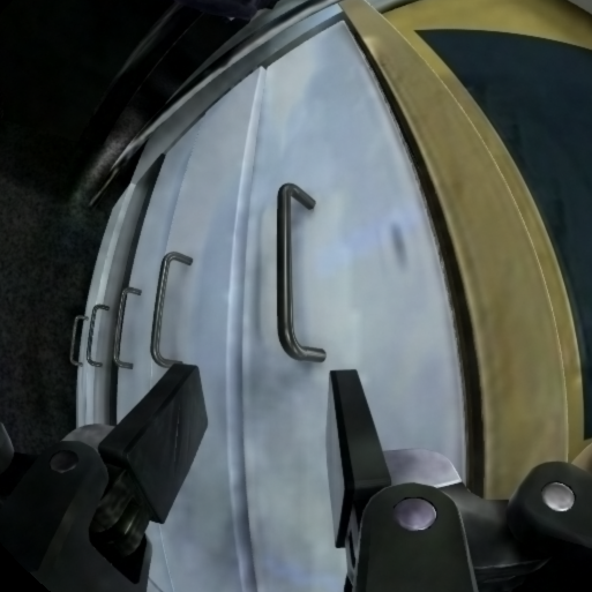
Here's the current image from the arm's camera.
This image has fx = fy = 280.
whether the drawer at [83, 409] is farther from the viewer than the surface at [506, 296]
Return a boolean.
true

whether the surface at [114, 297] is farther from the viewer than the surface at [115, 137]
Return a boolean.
false

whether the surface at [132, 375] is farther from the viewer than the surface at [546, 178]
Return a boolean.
true

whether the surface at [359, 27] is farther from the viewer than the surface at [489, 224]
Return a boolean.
true

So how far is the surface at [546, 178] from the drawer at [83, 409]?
approx. 73.1 centimetres

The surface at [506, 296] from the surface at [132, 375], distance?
approx. 38.5 centimetres

